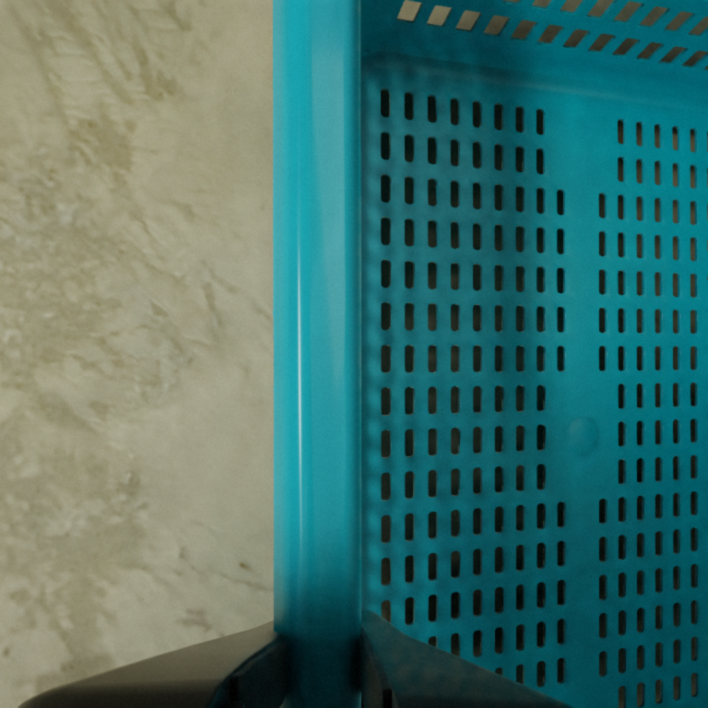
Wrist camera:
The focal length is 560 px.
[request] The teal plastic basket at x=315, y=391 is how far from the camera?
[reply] That's 8.7 centimetres.
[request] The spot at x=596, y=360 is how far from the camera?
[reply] That's 22.2 centimetres.
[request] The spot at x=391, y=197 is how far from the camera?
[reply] That's 20.0 centimetres.
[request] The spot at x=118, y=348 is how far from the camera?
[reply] That's 19.5 centimetres.
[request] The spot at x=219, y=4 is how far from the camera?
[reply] That's 19.7 centimetres.
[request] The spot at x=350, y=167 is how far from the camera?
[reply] That's 8.9 centimetres.
